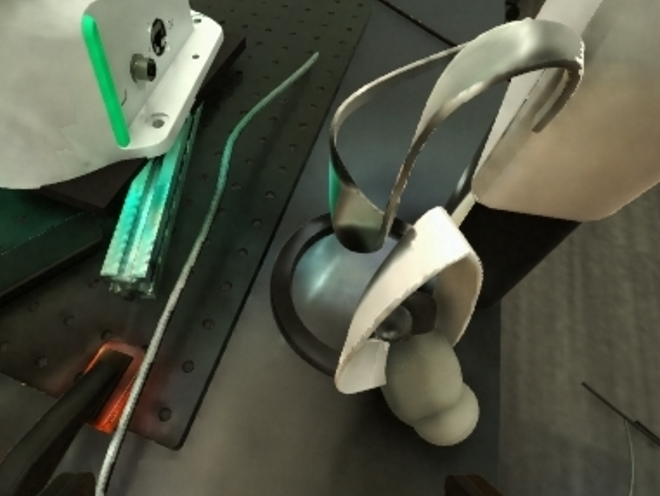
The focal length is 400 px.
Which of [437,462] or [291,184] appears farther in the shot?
[291,184]

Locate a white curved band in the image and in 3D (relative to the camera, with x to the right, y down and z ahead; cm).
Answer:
(416, 318), at (3.2, 2.9, 17.1)

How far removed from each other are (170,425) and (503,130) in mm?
189

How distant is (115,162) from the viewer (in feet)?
0.765

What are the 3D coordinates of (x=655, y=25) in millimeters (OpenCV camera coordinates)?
(69, -49, 101)

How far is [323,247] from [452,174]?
120 millimetres

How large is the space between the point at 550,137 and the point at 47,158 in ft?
0.802

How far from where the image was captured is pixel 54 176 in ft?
0.707

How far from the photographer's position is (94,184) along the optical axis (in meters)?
0.221

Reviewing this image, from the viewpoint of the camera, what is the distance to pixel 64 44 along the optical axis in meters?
0.176

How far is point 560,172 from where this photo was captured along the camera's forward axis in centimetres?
14.7

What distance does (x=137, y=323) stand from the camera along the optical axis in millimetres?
209

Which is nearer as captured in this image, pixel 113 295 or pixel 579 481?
pixel 113 295

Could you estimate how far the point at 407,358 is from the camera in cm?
18.1

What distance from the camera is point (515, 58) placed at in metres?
0.101

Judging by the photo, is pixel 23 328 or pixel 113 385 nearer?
pixel 113 385

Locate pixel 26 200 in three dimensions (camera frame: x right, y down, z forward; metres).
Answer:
(-0.215, -0.033, 0.245)

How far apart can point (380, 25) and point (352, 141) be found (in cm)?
18.5
